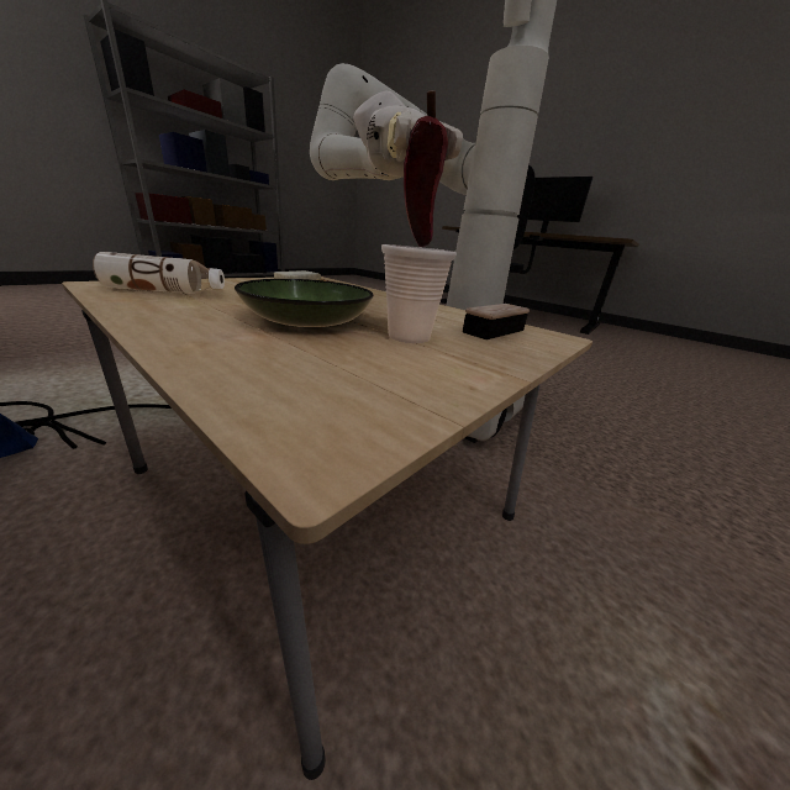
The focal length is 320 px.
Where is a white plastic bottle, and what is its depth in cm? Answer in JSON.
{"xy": [147, 267], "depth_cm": 58.2}
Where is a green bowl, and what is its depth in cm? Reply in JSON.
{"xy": [268, 301], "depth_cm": 41.4}
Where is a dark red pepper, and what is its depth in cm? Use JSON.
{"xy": [421, 142], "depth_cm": 35.9}
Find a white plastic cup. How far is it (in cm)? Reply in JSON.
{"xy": [419, 293], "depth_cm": 42.2}
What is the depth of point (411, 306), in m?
0.432
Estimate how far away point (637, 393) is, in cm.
160.0
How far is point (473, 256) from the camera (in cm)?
88.7
